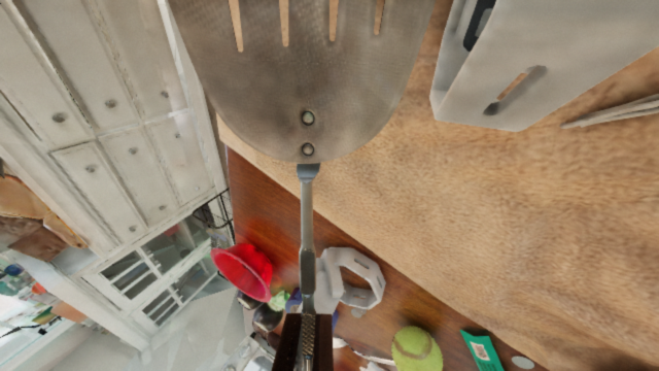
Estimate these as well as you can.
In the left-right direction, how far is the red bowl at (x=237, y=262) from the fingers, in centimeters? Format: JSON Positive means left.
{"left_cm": 19.3}
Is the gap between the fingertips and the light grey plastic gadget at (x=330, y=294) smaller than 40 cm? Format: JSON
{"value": true}
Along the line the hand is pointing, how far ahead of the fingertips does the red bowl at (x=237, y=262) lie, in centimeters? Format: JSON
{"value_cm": 32.1}
